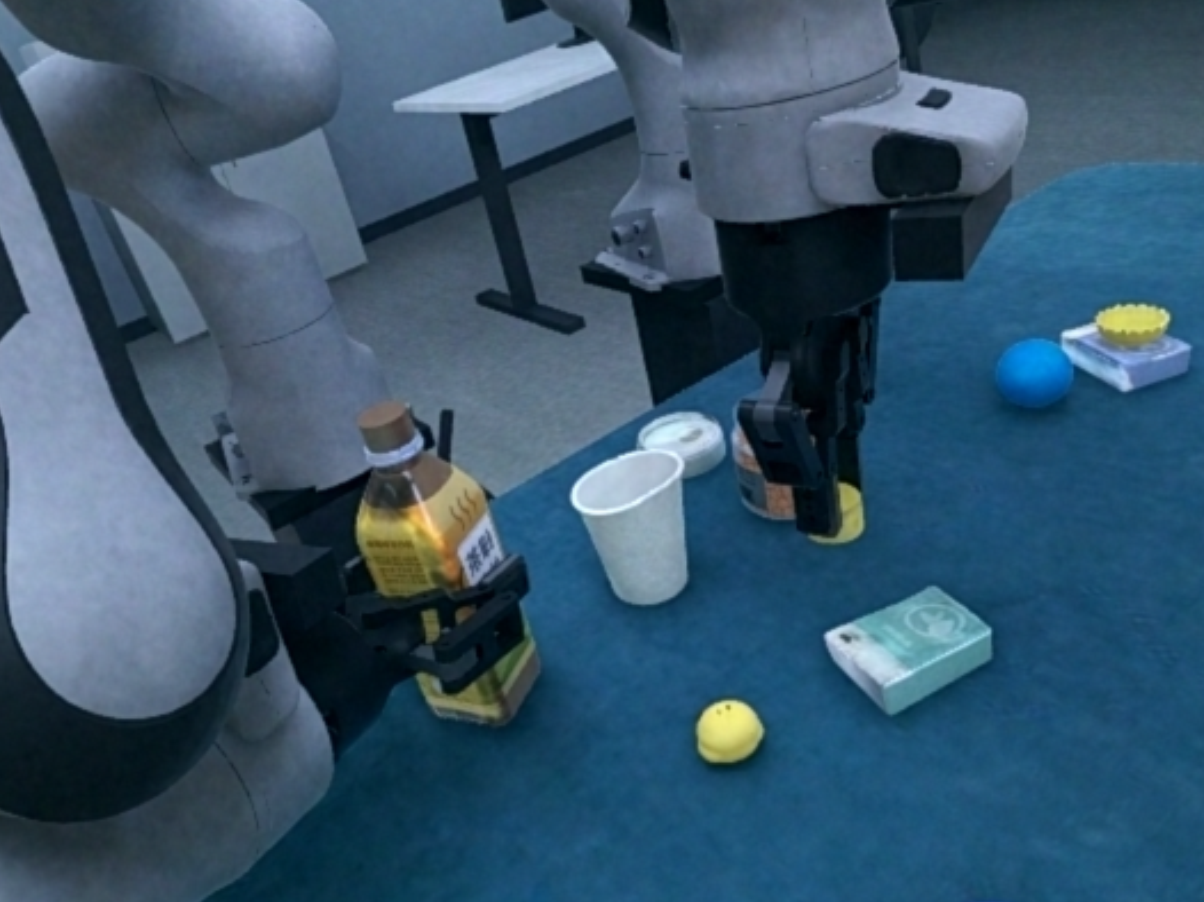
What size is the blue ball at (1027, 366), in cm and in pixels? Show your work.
Real size ≈ 4.9 cm
Edge pixels: (1009, 348), (1059, 398)
Size in the image = √((1059 − 1009)² + (398 − 348)²) = 71 px
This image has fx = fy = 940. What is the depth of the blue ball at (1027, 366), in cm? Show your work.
Depth = focal length × real size / size in the image = 940 × 4.9 / 71 = 64.9 cm
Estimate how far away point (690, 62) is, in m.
0.378
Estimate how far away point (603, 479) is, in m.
0.629
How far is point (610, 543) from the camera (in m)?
0.596
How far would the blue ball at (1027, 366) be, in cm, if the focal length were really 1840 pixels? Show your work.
Depth = focal length × real size / size in the image = 1840 × 4.9 / 71 = 127.0 cm
